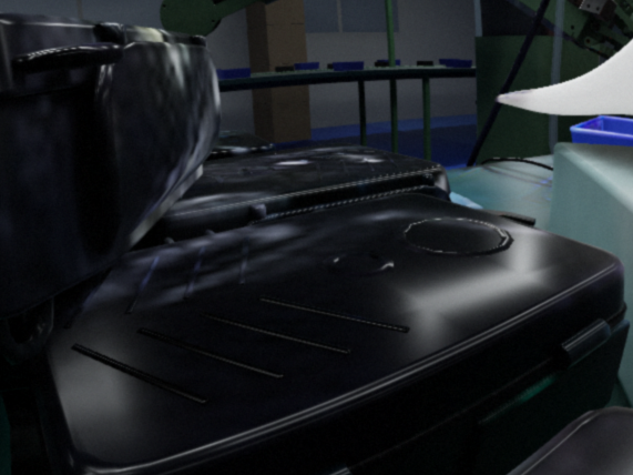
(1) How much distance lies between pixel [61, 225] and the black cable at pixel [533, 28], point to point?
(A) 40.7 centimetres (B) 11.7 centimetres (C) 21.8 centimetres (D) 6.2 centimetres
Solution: (A) 40.7 centimetres
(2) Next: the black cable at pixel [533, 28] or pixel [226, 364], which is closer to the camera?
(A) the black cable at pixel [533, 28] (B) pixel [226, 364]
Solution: (B) pixel [226, 364]
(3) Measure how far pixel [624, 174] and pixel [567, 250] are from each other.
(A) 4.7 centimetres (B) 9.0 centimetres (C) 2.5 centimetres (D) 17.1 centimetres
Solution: (B) 9.0 centimetres
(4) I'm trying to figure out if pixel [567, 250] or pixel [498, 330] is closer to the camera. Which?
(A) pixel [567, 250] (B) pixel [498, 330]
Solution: (B) pixel [498, 330]
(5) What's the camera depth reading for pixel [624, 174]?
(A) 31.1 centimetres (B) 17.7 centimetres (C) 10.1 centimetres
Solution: (B) 17.7 centimetres
